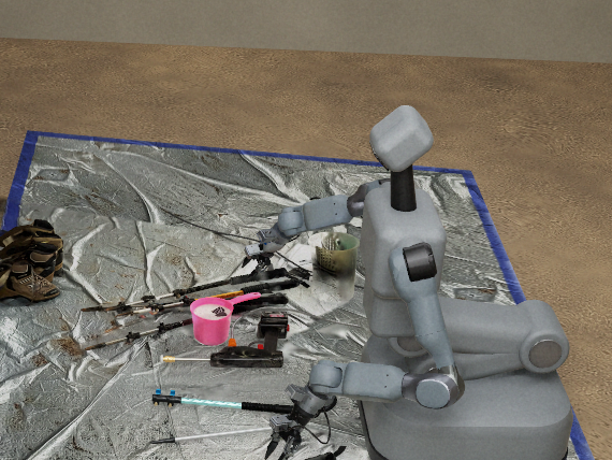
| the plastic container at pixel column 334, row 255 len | 0.26 m. |
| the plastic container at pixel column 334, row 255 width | 0.16 m. |
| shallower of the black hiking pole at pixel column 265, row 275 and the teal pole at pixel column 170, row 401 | The teal pole. |
